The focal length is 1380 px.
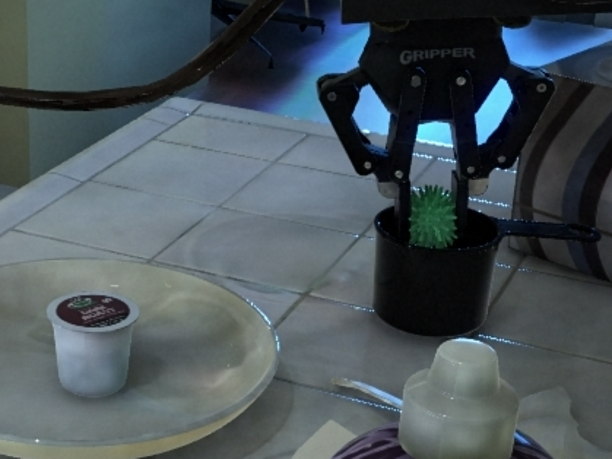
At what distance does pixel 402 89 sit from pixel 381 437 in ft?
1.635

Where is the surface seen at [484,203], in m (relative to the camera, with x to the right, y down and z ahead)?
(0.133, -0.019, 1.066)

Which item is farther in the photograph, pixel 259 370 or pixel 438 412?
pixel 259 370

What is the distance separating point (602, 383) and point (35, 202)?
1.417 ft

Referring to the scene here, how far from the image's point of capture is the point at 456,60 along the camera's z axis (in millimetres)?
806

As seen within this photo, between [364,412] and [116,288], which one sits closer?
[364,412]

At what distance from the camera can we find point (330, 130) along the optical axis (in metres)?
1.201

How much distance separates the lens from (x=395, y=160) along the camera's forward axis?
826 millimetres

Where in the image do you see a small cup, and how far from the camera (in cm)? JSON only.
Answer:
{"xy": [86, 338], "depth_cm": 72.2}

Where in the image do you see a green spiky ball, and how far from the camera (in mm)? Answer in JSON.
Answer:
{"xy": [440, 215], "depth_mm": 845}

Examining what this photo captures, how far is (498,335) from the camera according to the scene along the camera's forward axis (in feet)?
2.831

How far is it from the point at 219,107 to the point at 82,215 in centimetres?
27.6

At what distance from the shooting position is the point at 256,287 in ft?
2.963

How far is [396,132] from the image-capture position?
81.6 centimetres

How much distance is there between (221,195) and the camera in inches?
41.35

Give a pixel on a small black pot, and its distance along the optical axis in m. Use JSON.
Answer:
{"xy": [437, 293], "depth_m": 0.835}

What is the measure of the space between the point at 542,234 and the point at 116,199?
1.092 feet

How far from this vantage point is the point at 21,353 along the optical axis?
78.3 centimetres

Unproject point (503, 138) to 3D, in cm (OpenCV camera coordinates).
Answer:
(11.7, -5.4, 84.8)
